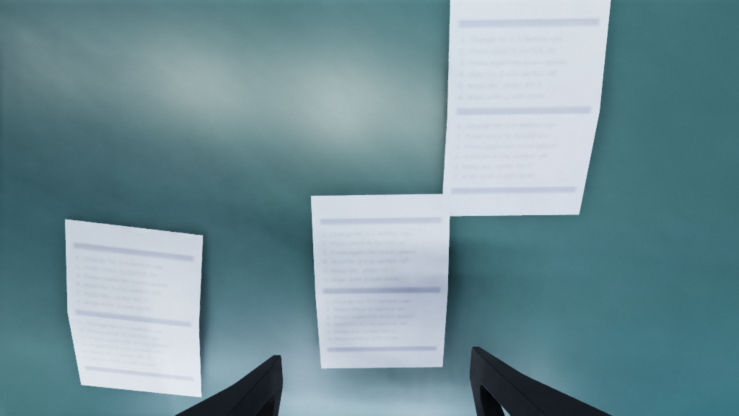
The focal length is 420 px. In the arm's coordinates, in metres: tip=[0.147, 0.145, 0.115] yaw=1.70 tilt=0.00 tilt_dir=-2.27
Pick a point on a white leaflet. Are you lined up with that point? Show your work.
White leaflet: at (126, 318)
Spot straight below the gripper: (375, 326)
Error right in the image ≈ -0.109 m
Error up in the image ≈ 0.005 m
Image right, in the arm's axes = (cos(yaw), sin(yaw)) = (cos(1.70), sin(1.70)) = (-0.129, 0.992)
Image up, in the arm's axes = (-sin(yaw), cos(yaw)) = (-0.992, -0.129)
Move = error right × image right + error up × image up = -0.109 × (-0.129, 0.992) + 0.005 × (-0.992, -0.129) = (0.009, -0.109) m
Target = tip + move = (0.147, 0.145) + (0.009, -0.109) = (0.156, 0.036) m
Distance to move = √(0.009² + (-0.109)²) = 0.109 m
Lined up (within 0.02 m)? 0.109 ≥ 0.02, so no
